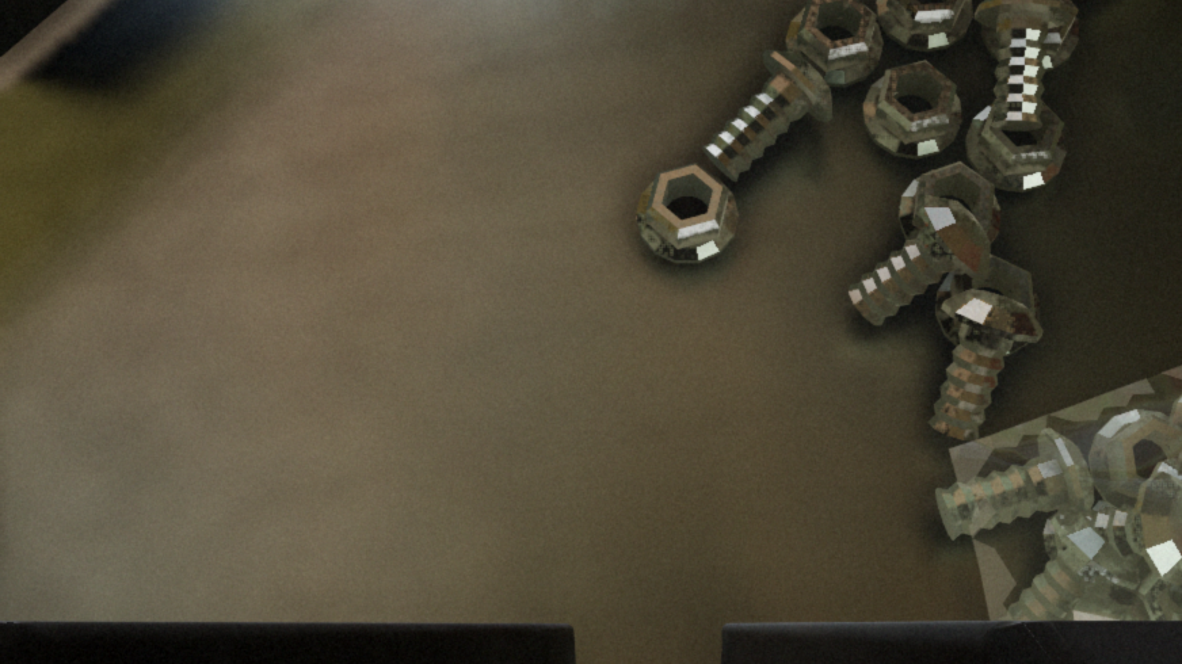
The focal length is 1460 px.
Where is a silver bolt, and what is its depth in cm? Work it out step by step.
Position in the image: (965, 374)
Opposite edges: (928, 422), (1006, 296)
Size in the image = √((1006 - 928)² + (422 - 296)²) = 148 px
Physical size ≈ 1.6 cm
Distance from the camera = focal length · physical size / size in the image = 1460 · 1.6 / 148 = 15.8 cm
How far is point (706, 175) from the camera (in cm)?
15.9
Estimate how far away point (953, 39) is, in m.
0.170
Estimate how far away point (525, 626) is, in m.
0.073
